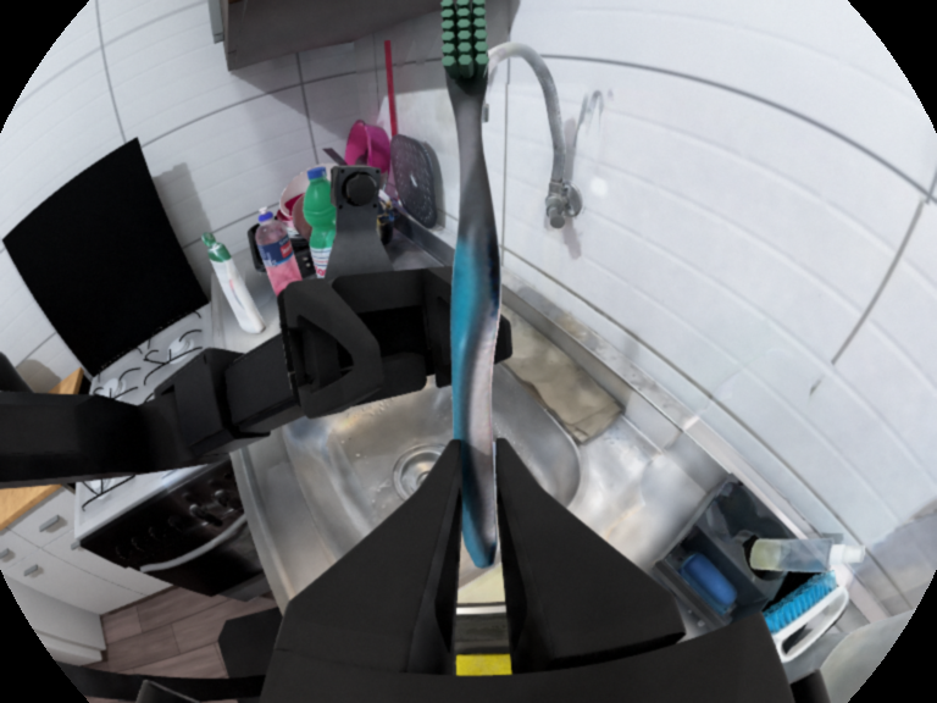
the clear spray bottle at (763, 557) lateral position vs fingertips	Right 346 millimetres
gripper tip distance to the beige folded cloth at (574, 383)	447 millimetres
the tap spout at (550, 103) sideways correction	Right 84 millimetres
Wrist image vertical direction from the tool axis for the clear spray bottle at (763, 557)	Down
estimated depth of the tap spout	315 millimetres
in-hand camera vertical offset from the tool axis to the tap spout	Up 171 millimetres
estimated depth of the clear spray bottle at (763, 557)	269 millimetres
